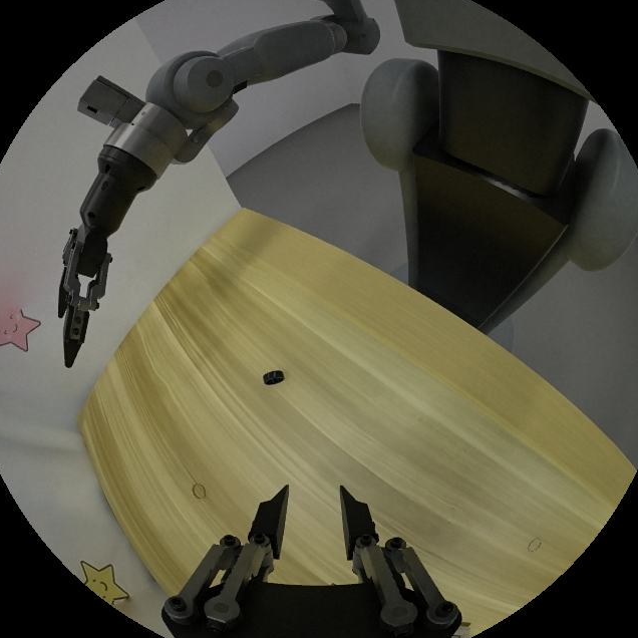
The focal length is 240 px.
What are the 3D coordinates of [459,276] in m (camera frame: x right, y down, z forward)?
(0.201, -0.061, 0.305)

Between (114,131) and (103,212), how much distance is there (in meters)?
0.075

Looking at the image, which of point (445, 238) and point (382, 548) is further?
point (445, 238)

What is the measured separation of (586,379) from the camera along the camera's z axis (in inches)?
25.46

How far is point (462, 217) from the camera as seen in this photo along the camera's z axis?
20.2cm

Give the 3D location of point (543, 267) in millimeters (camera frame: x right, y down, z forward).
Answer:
(233, -54, 173)

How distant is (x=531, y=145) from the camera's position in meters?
0.090

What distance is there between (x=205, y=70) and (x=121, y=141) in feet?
0.319

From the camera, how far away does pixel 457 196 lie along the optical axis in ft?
0.599

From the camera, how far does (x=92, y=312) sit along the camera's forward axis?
0.967 ft

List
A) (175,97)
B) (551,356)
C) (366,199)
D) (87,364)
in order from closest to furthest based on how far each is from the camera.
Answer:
(175,97) < (87,364) < (551,356) < (366,199)

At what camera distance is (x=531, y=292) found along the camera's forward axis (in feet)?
0.709

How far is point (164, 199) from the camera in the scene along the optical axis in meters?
0.307

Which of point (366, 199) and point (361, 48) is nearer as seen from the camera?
point (361, 48)

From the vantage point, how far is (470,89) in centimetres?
8.9

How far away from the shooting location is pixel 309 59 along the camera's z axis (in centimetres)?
18.3

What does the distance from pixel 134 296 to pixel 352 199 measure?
1440 millimetres

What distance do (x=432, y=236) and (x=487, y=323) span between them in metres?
0.229

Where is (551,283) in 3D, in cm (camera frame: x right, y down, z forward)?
(127.5, -19.5, 89.5)

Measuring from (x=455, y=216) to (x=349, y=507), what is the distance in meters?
0.264

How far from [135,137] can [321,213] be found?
1.449 m

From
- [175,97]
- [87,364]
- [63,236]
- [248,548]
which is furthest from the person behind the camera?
[87,364]

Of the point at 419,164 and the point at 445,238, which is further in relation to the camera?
the point at 445,238
